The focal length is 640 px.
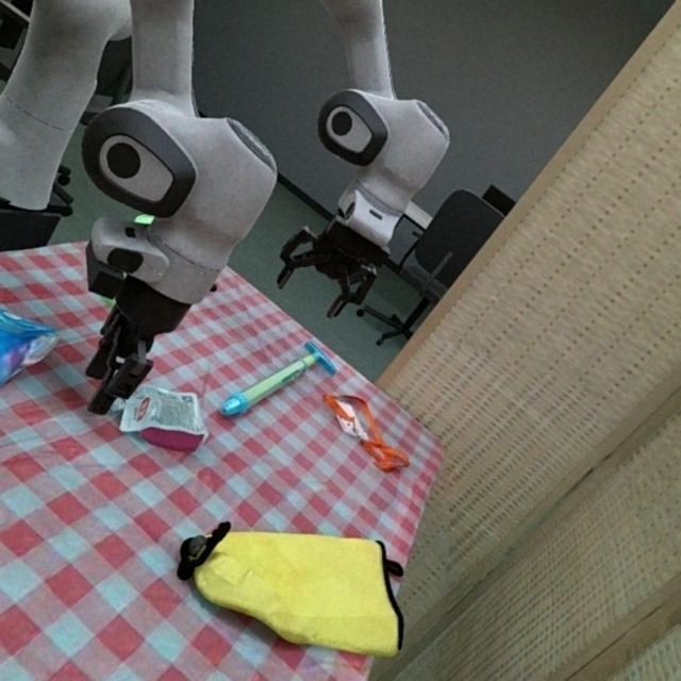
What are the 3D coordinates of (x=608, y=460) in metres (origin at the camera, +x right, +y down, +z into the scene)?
(0.510, 0.228, 1.230)

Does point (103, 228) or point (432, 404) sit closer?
point (103, 228)

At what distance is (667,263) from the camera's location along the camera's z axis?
1.176 meters

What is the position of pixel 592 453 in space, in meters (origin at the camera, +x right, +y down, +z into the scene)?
(0.487, 0.219, 1.248)

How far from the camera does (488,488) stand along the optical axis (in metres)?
1.341

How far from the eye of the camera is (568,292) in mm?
1232

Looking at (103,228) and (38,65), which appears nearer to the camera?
(103,228)

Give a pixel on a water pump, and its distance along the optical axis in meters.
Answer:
(238,403), 0.908 meters

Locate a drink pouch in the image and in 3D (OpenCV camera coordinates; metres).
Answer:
(166, 431), at (-0.206, 0.107, 0.762)

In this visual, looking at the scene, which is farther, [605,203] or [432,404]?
[432,404]

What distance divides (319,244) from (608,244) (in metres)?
0.579

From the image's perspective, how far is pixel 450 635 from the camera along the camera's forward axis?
1364 millimetres

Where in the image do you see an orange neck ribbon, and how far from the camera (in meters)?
(387, 465), 1.071 meters

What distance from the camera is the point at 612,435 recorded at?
4.038ft

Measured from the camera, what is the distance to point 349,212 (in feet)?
2.931

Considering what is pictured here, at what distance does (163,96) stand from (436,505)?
100.2 cm

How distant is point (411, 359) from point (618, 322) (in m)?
0.404

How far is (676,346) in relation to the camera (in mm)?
1198

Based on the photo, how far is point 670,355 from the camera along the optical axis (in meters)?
1.203

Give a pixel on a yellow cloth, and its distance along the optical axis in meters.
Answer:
(330, 584), 0.719 meters

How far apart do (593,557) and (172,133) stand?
93.6cm
